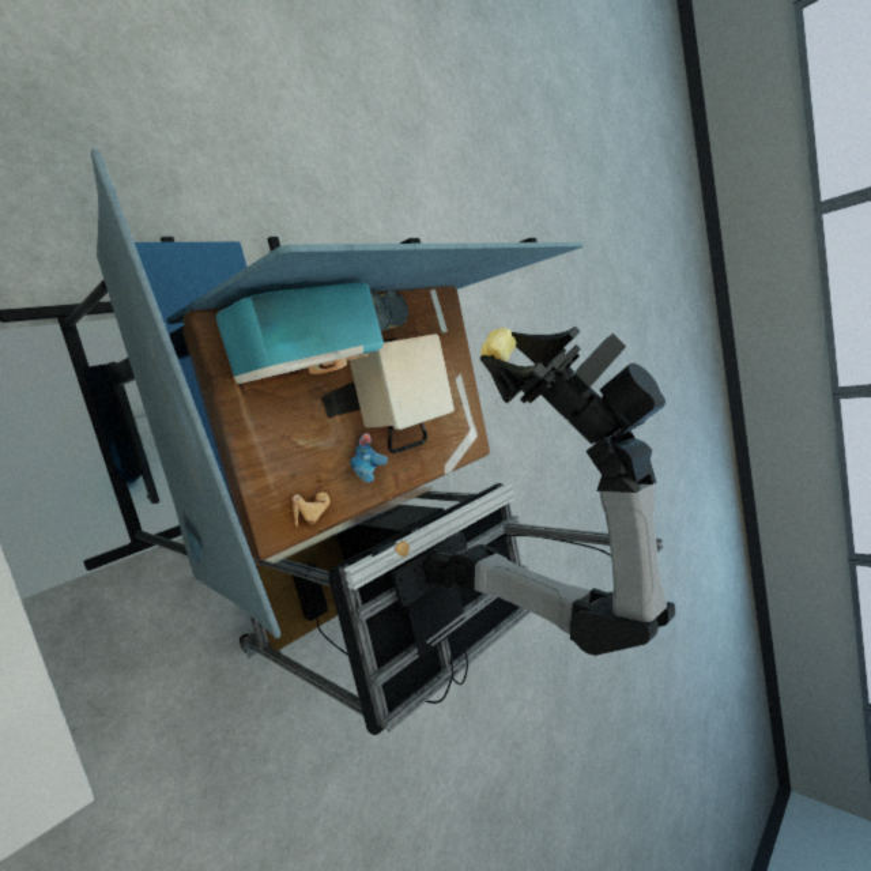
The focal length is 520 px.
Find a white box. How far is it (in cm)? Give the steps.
Pixel: (400, 398)
Endpoints: (321, 399), (446, 373)
Span in pixels = √((446 − 321)² + (399 − 373)²) = 128 px
Actual span ≈ 23.6 cm
Distance from the camera = focal length × actual span ÷ span in pixels = 520 × 23.6 ÷ 128 = 95.9 cm
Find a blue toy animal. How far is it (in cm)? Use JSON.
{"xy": [362, 463], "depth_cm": 90.3}
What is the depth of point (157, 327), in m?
0.595
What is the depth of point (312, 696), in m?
1.594
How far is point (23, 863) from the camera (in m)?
1.106
